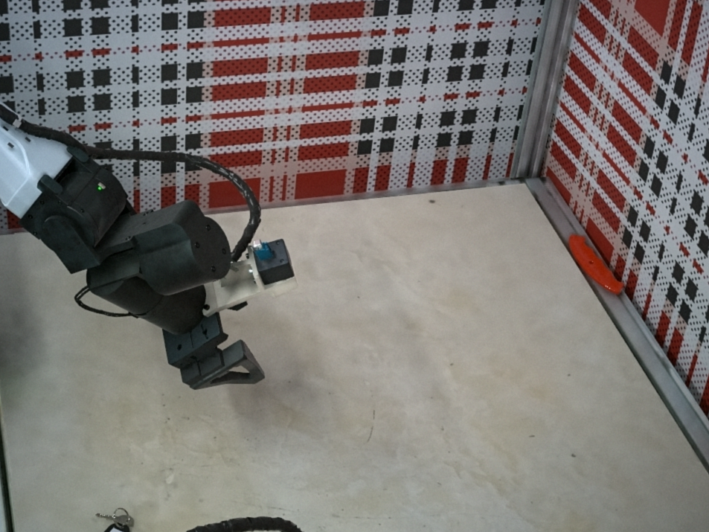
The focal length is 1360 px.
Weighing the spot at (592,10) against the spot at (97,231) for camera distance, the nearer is the spot at (97,231).
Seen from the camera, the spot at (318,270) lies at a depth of 1.61 metres.
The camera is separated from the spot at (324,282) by 1.59 metres.
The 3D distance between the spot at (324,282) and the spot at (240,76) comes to 0.27 metres.
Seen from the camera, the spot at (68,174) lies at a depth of 1.20 metres.
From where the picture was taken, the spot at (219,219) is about 1.67 metres away.
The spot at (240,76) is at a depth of 1.64 metres.
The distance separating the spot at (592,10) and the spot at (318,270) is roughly 0.46 metres.
